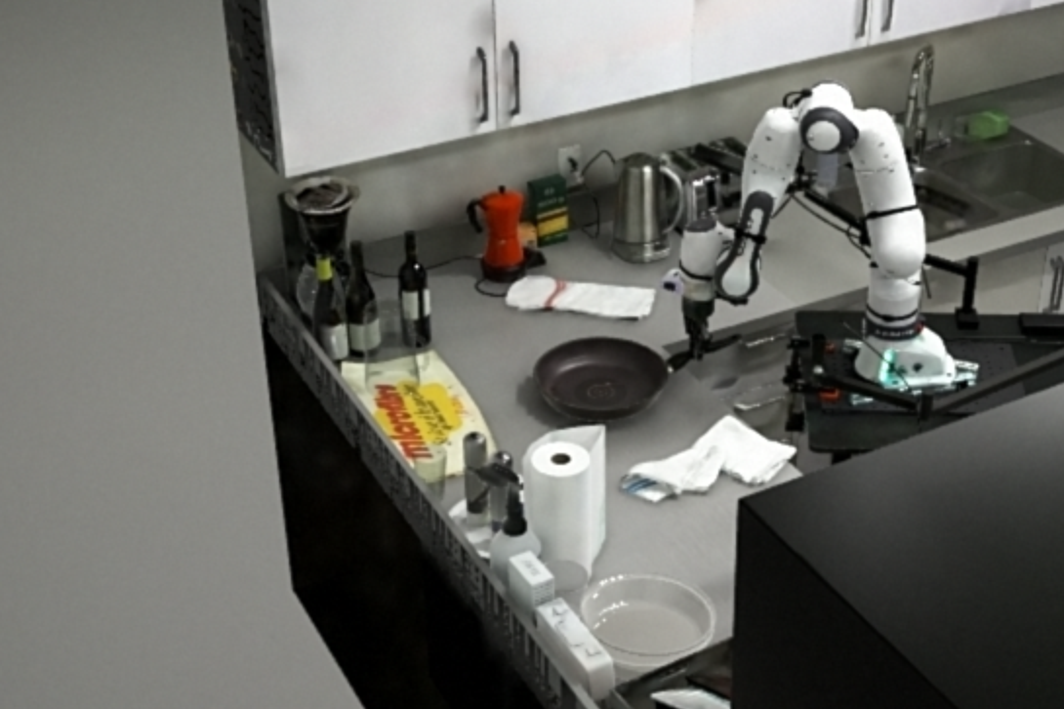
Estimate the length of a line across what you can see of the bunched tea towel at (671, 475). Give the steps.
True size ≈ 22.8 cm
Endpoints: (621, 488), (722, 463)
Apparent size = √((722 - 621)² + (488 - 463)²) = 104 px
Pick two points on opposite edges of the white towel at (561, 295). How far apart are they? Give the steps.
True size ≈ 36.9 cm
Endpoints: (509, 290), (651, 304)
Apparent size = √((651 - 509)² + (304 - 290)²) = 143 px
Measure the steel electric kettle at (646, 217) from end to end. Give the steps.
True size ≈ 28.7 cm
Endpoints: (644, 263), (649, 154)
Apparent size = √((649 - 644)² + (263 - 154)²) = 109 px
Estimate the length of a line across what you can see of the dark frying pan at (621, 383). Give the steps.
True size ≈ 31.3 cm
Endpoints: (532, 378), (667, 378)
Apparent size = 667 - 532 = 135 px
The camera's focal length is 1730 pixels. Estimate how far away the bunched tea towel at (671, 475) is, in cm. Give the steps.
Distance = focal length × true size / apparent size = 1730 × 22.8 / 104 = 379.3 cm
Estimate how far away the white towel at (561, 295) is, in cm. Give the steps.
Distance = focal length × true size / apparent size = 1730 × 36.9 / 143 = 446.4 cm
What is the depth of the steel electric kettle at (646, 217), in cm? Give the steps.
Distance = focal length × true size / apparent size = 1730 × 28.7 / 109 = 455.5 cm
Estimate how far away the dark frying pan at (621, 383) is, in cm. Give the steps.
Distance = focal length × true size / apparent size = 1730 × 31.3 / 135 = 401.1 cm
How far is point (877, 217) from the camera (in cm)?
369.4
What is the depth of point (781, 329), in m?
4.405
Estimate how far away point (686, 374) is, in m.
4.089
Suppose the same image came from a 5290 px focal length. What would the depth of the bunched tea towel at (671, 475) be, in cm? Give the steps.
Distance = focal length × true size / apparent size = 5290 × 22.8 / 104 = 1159.7 cm
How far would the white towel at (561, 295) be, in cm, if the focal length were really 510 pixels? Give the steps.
Distance = focal length × true size / apparent size = 510 × 36.9 / 143 = 131.6 cm
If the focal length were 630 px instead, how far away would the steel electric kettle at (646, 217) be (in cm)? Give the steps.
Distance = focal length × true size / apparent size = 630 × 28.7 / 109 = 165.9 cm
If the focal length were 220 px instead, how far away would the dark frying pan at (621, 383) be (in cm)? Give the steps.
Distance = focal length × true size / apparent size = 220 × 31.3 / 135 = 51.0 cm
